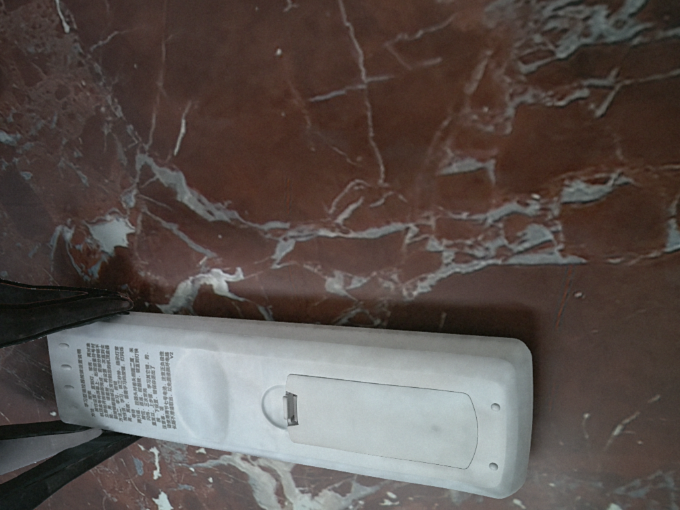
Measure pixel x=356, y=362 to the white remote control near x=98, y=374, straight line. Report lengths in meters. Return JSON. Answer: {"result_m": 0.104}
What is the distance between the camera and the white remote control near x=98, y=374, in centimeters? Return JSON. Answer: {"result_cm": 18.7}
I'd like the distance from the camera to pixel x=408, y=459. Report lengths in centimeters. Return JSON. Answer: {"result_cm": 15.3}
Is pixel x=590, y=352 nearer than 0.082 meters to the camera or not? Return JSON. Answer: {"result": false}
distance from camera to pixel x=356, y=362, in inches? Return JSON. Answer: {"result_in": 6.0}
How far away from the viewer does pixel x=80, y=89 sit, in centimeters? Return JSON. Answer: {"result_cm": 18.8}
